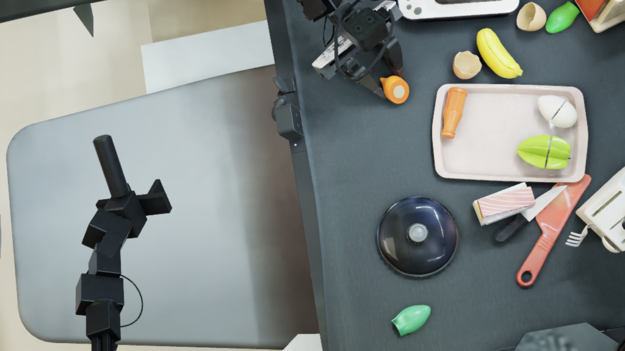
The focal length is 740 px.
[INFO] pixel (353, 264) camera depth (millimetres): 1102
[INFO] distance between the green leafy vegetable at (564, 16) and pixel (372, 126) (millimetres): 341
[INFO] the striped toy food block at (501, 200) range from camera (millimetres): 1034
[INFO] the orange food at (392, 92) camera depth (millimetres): 1126
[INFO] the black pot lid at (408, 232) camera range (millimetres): 1084
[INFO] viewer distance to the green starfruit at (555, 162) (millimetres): 1067
